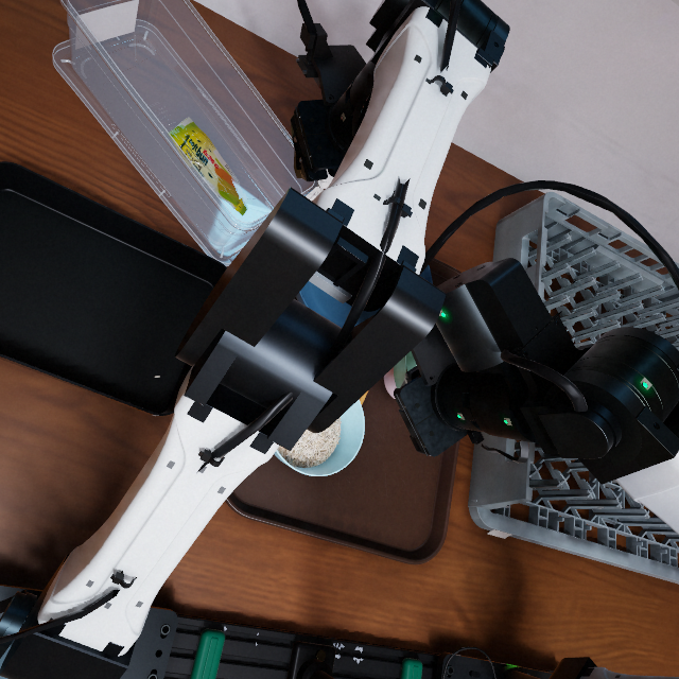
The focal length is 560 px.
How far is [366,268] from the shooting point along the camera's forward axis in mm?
277

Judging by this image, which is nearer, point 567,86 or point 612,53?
point 612,53

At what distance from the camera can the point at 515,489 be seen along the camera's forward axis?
682 mm

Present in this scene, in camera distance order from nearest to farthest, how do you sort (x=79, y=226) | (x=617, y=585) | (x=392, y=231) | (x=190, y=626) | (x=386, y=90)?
(x=392, y=231) < (x=386, y=90) < (x=190, y=626) < (x=79, y=226) < (x=617, y=585)

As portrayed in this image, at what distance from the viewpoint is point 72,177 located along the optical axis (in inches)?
24.35

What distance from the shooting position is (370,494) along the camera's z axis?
682mm

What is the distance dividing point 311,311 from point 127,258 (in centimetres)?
38.8

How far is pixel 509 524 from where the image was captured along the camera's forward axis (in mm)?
746

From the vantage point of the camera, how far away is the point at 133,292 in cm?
61.5

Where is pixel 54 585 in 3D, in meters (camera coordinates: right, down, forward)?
(-0.184, 0.158, 0.364)

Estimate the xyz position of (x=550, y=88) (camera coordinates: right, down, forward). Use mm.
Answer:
(302, -361, 785)

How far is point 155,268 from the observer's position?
633 mm

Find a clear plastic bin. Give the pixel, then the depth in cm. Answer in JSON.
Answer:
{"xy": [173, 44], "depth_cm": 67.4}

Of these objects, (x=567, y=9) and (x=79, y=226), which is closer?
(x=79, y=226)

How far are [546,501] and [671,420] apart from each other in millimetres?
490

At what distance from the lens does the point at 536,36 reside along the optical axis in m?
0.714

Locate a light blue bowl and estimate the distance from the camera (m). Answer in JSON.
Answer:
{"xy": [350, 417], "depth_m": 0.665}

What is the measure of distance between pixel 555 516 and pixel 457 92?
65.3cm

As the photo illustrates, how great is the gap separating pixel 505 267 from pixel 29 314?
468 mm
